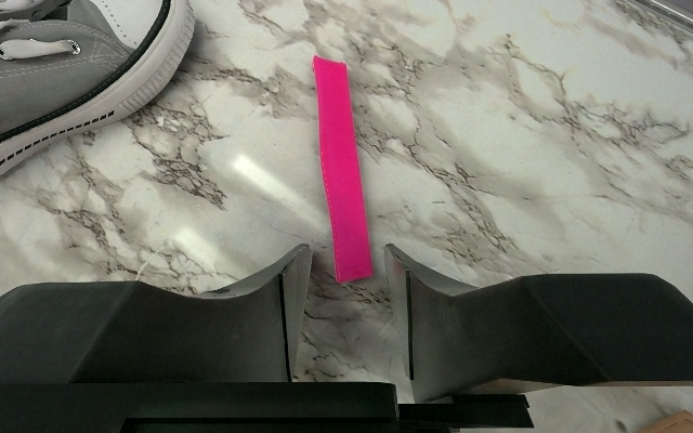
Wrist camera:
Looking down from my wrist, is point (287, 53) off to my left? Yes.
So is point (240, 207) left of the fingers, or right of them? Left.
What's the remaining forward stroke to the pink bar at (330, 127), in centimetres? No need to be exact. 7 centimetres.
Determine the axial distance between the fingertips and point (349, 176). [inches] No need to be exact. 2 inches.
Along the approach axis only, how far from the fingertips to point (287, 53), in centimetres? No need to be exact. 15 centimetres.
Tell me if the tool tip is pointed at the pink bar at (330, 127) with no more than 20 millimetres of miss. No.
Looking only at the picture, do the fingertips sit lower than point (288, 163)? Yes.
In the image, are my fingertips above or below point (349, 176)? Below.
